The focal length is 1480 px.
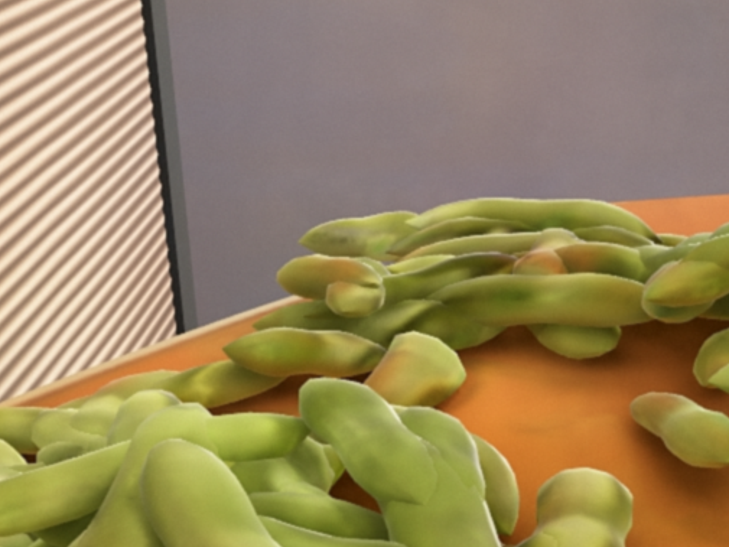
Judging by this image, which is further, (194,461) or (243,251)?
(243,251)

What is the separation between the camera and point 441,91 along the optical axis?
2266 mm

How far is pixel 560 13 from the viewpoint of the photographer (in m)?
2.208

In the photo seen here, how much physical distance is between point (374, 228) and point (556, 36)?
196.3cm

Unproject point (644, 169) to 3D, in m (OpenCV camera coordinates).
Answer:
(0.429, -0.159, 2.264)

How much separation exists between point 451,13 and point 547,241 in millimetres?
1992

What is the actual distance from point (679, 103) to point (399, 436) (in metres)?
2.121

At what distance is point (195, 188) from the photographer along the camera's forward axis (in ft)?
7.751

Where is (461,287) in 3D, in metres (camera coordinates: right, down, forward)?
(0.017, 0.003, 0.259)

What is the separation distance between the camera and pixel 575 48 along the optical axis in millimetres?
2221

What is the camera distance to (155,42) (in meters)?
1.888

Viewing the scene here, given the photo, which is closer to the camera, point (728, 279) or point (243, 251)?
point (728, 279)

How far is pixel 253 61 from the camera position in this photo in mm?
2288

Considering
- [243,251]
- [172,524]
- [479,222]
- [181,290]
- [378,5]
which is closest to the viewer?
[172,524]

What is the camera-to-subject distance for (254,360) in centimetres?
23.6

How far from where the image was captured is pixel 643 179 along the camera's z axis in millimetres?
2269

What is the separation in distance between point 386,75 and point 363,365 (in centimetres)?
205.0

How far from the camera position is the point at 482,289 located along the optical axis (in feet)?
0.841

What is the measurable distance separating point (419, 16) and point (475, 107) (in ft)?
0.537

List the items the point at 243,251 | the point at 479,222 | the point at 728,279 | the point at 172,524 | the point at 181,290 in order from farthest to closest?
the point at 243,251 > the point at 181,290 > the point at 479,222 > the point at 728,279 > the point at 172,524

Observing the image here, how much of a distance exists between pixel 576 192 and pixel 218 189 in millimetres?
566

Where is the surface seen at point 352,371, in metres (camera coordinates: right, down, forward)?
(-0.002, 0.016, 0.245)
